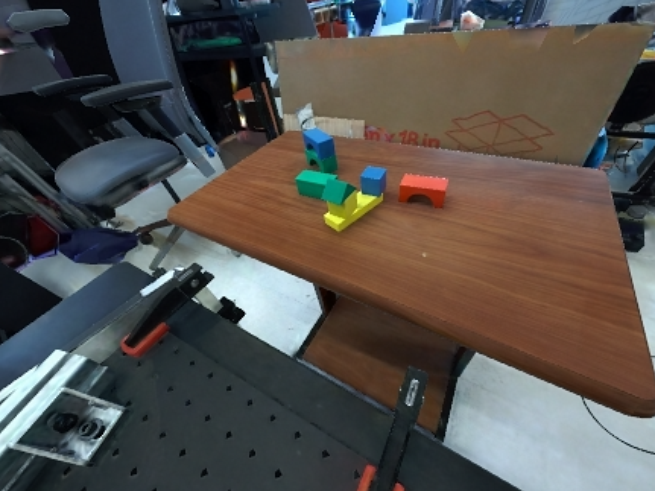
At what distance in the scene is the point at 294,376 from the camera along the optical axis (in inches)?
9.71

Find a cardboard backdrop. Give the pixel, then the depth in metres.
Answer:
[461,110], 0.422 metres

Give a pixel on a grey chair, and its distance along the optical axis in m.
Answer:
(101, 175), 0.970 m

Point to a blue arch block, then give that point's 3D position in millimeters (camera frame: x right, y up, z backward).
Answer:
(319, 142), at (-10, 162, -399)

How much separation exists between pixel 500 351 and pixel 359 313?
82.2cm

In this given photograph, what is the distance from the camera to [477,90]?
1.303 feet

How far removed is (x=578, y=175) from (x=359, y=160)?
1.085 ft

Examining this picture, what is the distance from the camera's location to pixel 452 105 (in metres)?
0.427

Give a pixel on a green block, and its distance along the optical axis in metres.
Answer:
(336, 187), 0.304 metres

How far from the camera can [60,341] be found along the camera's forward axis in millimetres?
318

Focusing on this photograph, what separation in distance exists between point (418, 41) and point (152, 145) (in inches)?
46.27

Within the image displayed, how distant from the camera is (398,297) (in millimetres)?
256

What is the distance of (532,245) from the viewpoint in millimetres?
274

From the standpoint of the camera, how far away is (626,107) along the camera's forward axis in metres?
0.819

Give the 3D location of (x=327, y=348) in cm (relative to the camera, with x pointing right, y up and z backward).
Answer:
(0.5, -37.8, -93.4)

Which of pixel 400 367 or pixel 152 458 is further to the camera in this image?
pixel 400 367

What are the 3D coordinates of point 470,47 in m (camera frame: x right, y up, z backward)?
(0.223, 0.306, -0.378)

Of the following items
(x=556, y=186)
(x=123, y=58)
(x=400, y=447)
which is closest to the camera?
(x=400, y=447)

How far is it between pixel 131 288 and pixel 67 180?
3.463 feet

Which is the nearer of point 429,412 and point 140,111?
point 429,412

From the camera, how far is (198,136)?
1.153 meters
